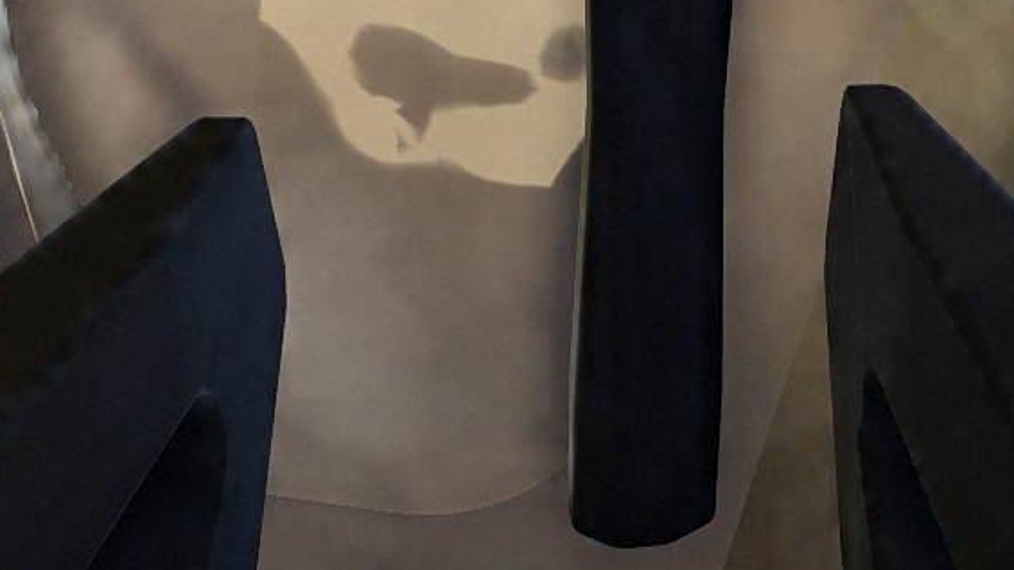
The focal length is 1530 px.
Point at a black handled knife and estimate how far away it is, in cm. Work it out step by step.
Position in the image: (629, 402)
Endpoints: (587, 68), (726, 70)
Size in the image = √((726 - 587)² + (70 - 68)²) = 139 px
Real size ≈ 1.4 cm
Depth = focal length · real size / size in the image = 1530 · 1.4 / 139 = 15.4 cm
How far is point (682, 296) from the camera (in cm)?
16.4
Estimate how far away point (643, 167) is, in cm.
15.7
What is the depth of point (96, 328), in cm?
6.0
